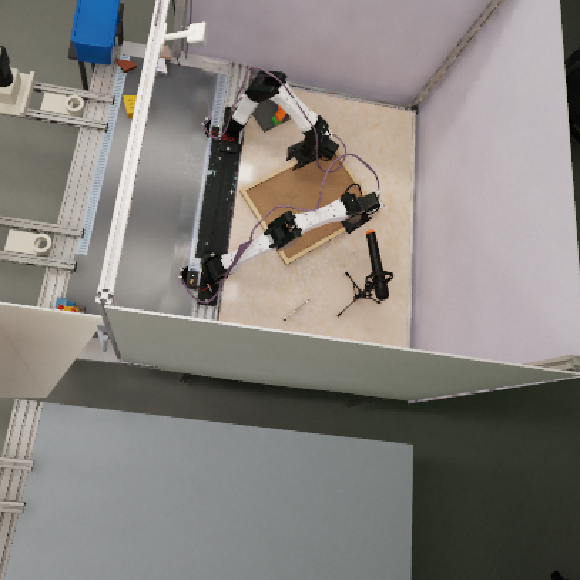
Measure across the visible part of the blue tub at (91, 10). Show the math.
True size ≈ 16.5 cm
Edge pixels: (74, 16), (118, 24)
Size in the image = √((118 - 74)² + (24 - 16)²) = 45 px
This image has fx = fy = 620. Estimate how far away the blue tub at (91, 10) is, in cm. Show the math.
Distance = focal length · true size / size in the image = 620 · 16.5 / 45 = 227.3 cm
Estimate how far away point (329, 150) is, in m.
2.174
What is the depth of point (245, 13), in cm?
225.7
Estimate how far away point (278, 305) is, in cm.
224.1
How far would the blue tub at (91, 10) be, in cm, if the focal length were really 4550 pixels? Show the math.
Distance = focal length · true size / size in the image = 4550 · 16.5 / 45 = 1668.3 cm
